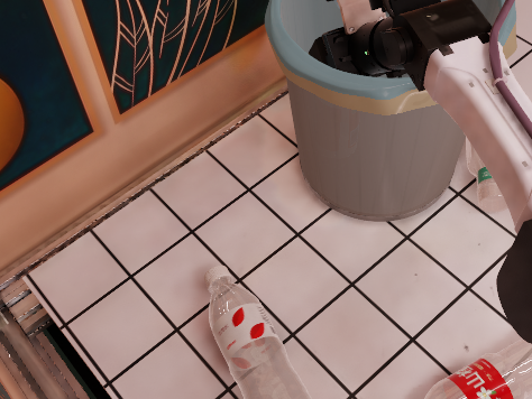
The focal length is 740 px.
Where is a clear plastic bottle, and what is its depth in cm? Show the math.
Position in the image: (254, 358)
Endpoints: (224, 358), (276, 331)
Span in the image = √((276 - 224)² + (358 - 331)²) = 59 px
True span ≈ 6.5 cm
Depth = focal length × true span / span in the image = 740 × 6.5 / 59 = 81.5 cm
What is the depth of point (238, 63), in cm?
108.9
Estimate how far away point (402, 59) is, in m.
0.680
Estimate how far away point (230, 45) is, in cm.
105.3
